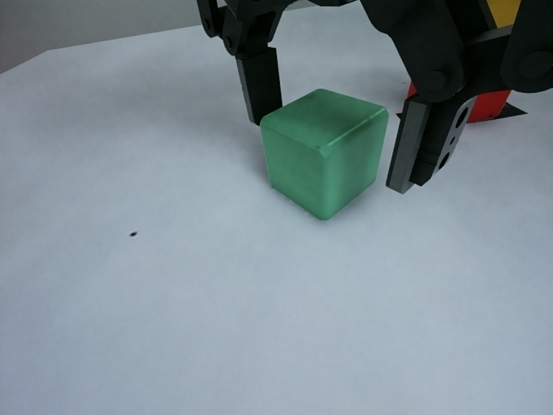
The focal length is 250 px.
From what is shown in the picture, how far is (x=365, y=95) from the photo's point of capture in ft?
0.792

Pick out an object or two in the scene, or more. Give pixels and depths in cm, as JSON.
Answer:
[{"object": "green block", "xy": [329, 145], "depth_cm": 10.7}]

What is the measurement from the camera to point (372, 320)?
0.336 ft

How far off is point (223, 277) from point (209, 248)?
0.067ft

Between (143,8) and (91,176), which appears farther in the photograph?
(143,8)

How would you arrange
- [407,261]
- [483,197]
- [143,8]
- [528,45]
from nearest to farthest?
[528,45], [407,261], [483,197], [143,8]

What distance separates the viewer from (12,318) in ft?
0.404

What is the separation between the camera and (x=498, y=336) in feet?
0.307

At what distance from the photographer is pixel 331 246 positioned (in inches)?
5.09

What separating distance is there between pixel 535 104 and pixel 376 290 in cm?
21.3

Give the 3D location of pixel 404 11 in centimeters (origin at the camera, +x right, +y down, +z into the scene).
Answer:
(3.1, -4.8, 6.1)

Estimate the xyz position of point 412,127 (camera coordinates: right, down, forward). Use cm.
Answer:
(4.3, -2.5, 8.0)

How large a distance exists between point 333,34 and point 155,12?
43.7 cm

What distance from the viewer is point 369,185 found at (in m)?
0.152

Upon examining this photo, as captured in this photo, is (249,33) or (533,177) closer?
(249,33)

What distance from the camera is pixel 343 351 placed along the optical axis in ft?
0.316

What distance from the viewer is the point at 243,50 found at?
0.127m

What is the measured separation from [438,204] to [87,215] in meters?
0.217
